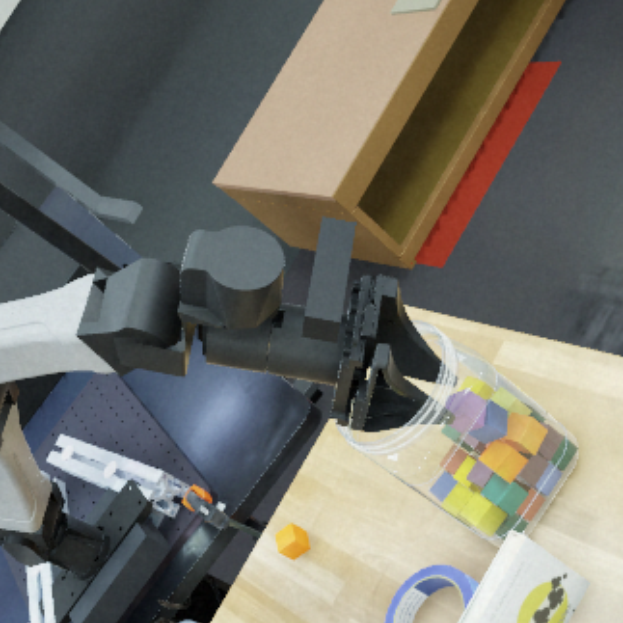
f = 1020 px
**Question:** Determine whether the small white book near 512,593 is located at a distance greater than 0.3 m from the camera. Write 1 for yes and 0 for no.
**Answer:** 1

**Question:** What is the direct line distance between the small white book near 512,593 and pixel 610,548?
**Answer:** 0.1 m.

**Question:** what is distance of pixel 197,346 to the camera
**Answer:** 1.5 m.

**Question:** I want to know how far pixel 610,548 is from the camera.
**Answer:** 0.8 m.

